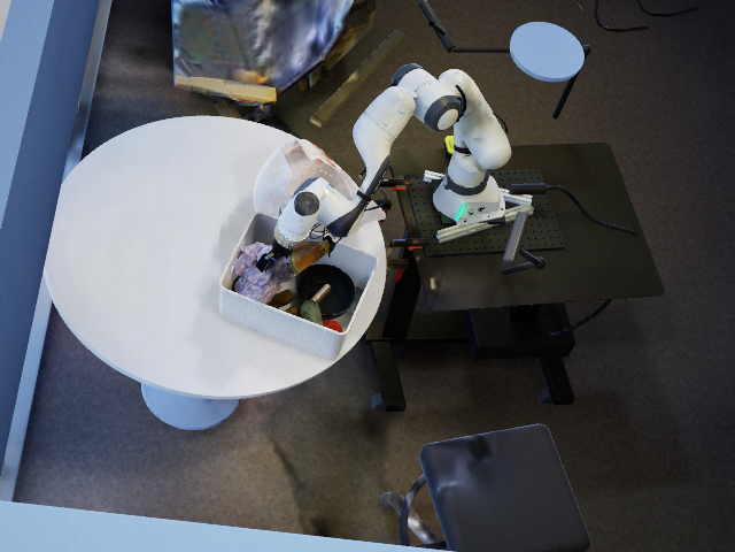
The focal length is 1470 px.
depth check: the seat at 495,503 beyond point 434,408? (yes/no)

No.

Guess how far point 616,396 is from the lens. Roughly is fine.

5.1 meters.

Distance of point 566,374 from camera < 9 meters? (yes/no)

Yes.

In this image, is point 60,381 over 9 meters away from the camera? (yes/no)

No.

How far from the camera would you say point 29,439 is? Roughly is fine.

4.6 meters.

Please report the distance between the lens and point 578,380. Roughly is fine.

5.2 meters.

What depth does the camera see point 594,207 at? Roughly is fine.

4.6 meters.

